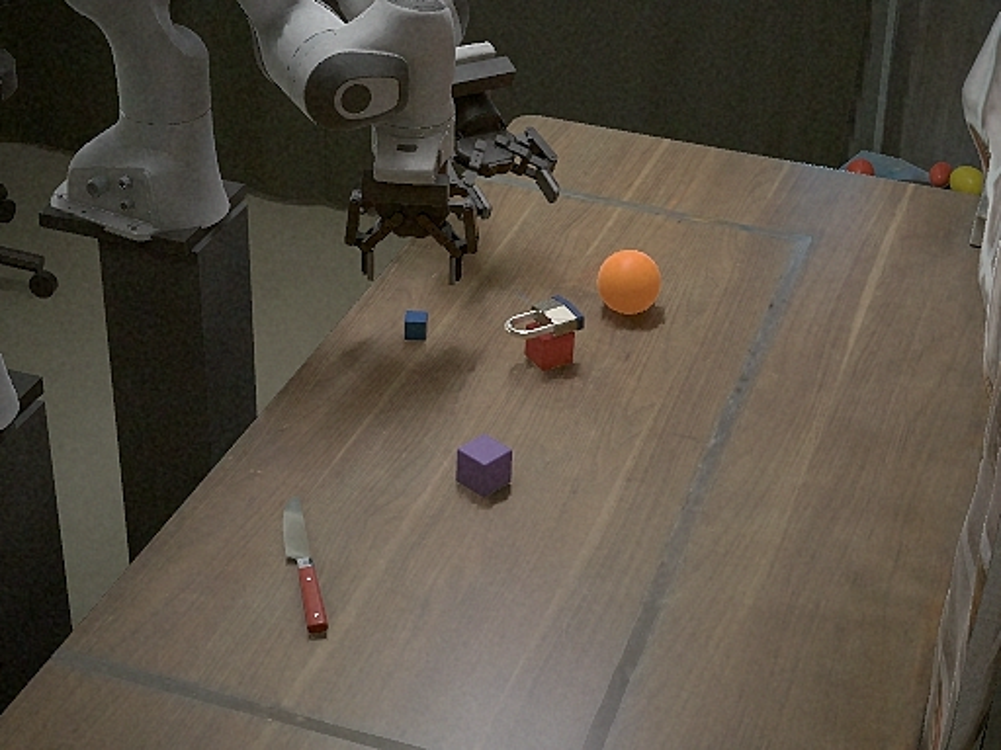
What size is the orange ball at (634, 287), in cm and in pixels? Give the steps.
Actual size ≈ 7.3 cm
Edge pixels: (607, 259), (651, 304)
Size in the image = √((651 - 607)² + (304 - 259)²) = 63 px
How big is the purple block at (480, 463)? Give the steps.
Actual size ≈ 6.4 cm
Edge pixels: (457, 450), (510, 480)
Size in the image = √((510 - 457)² + (480 - 450)²) = 61 px
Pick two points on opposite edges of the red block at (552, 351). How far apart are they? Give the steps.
Actual size ≈ 5.6 cm
Edge pixels: (524, 354), (572, 350)
Size in the image = √((572 - 524)² + (354 - 350)²) = 48 px
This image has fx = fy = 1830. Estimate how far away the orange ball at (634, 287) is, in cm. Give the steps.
Distance from the camera = focal length × actual size / size in the image = 1830 × 7.3 / 63 = 212.0 cm
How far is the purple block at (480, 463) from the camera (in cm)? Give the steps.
Distance from the camera = focal length × actual size / size in the image = 1830 × 6.4 / 61 = 192.0 cm
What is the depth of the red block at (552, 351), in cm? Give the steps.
Distance from the camera = focal length × actual size / size in the image = 1830 × 5.6 / 48 = 213.5 cm
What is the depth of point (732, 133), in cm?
379.3
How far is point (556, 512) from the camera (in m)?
1.82
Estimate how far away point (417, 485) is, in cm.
185.6
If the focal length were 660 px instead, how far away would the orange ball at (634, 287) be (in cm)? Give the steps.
Distance from the camera = focal length × actual size / size in the image = 660 × 7.3 / 63 = 76.5 cm
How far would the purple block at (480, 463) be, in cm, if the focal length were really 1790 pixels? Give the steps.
Distance from the camera = focal length × actual size / size in the image = 1790 × 6.4 / 61 = 187.8 cm
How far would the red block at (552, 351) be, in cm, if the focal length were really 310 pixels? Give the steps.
Distance from the camera = focal length × actual size / size in the image = 310 × 5.6 / 48 = 36.2 cm
